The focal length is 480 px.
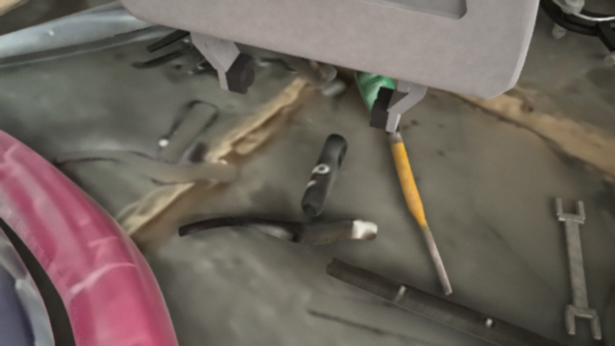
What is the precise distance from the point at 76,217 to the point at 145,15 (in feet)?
0.455

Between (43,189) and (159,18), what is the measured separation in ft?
0.495

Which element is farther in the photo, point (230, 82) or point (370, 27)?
point (230, 82)

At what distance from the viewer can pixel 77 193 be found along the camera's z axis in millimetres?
326

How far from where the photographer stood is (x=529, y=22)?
182 mm

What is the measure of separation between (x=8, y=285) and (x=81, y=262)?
0.043m

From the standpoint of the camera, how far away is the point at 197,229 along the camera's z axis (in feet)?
1.112

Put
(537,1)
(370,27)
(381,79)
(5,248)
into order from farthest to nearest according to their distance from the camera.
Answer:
(381,79) > (5,248) > (370,27) > (537,1)

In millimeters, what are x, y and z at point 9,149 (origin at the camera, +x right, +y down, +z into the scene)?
(-210, -17, 339)

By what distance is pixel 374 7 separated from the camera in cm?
19.9

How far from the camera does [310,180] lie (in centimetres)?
33.8

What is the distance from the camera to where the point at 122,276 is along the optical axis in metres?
0.283

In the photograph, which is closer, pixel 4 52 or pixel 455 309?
pixel 455 309

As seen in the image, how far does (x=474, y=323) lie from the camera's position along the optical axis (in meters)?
0.285

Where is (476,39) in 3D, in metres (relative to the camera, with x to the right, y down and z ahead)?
(0.068, -0.054, 0.194)

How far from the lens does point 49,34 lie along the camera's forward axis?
0.432m

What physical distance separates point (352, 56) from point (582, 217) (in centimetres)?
22.7
